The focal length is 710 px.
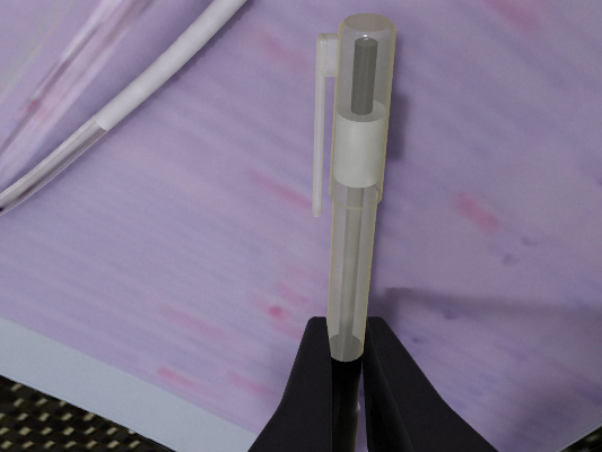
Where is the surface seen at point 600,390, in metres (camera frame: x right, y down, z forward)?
(0.075, 0.041, 0.177)

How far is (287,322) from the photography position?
0.16 m

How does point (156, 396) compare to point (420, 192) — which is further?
point (156, 396)

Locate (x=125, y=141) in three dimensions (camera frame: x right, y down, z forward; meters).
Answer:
(-0.033, -0.016, 0.134)

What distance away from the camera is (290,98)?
5.06 inches

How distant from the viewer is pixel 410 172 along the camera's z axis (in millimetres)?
138

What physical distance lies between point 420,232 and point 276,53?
0.05 metres

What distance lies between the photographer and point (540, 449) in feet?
0.63

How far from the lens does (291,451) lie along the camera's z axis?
9.5 cm

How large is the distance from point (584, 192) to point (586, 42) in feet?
0.10

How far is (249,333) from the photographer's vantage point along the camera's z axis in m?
0.17

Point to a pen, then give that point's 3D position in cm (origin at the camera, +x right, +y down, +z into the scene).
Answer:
(356, 119), at (0.8, -1.6, 10.5)

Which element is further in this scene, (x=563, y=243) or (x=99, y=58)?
(x=563, y=243)

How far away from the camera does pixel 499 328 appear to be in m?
0.16

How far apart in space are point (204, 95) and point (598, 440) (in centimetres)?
14.4

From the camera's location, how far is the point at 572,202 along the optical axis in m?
0.14

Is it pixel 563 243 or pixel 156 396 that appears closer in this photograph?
pixel 563 243

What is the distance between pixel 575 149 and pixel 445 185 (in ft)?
0.08

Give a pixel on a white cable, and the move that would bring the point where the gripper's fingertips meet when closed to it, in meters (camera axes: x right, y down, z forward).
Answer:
[174,51], offset (-0.030, -0.052, -0.027)
